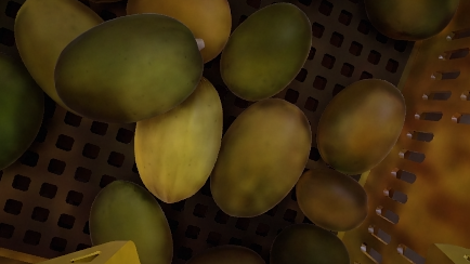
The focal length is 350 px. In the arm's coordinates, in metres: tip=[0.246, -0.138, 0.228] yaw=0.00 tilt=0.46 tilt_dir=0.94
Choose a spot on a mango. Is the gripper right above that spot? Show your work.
Mango: pixel (344, 126)
Going straight down, the gripper lands at: (216, 155)
Gap right in the picture ≈ 0.095 m
Gap up in the picture ≈ 0.018 m
Picture right, in the arm's axes = (cos(yaw), sin(yaw)) = (cos(0.00), sin(0.00)) = (1.000, 0.000)
Picture up, in the arm's axes = (-sin(yaw), cos(yaw)) = (0.000, 1.000)
Move = gap right × picture right + gap up × picture up = 0.095 × (1.000, 0.000) + 0.018 × (0.000, 1.000) = (0.095, 0.018) m
Target = tip + move = (0.246, -0.138) + (0.095, 0.018) = (0.341, -0.120) m
Length of the move = √(0.095² + 0.018²) = 0.097 m
Lined up (within 0.02 m)? 0.097 ≥ 0.02, so no
